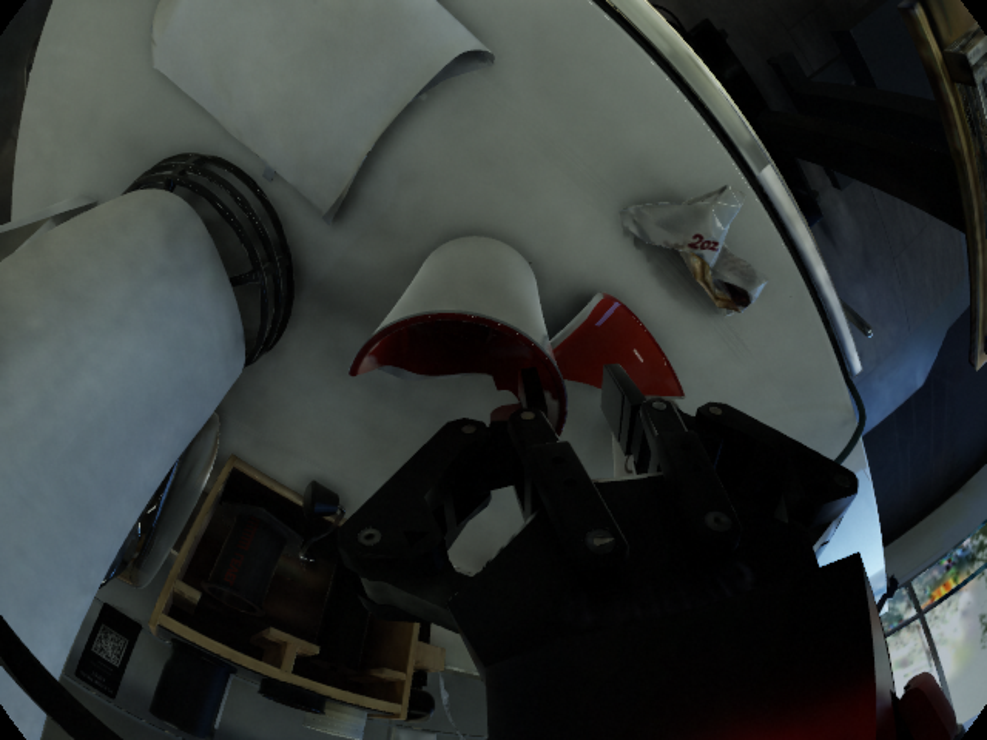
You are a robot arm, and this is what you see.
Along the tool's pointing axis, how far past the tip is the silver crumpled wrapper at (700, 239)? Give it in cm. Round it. approx. 4 cm
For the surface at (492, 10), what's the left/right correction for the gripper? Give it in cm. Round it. left 3 cm
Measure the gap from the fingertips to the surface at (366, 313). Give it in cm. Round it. approx. 15 cm
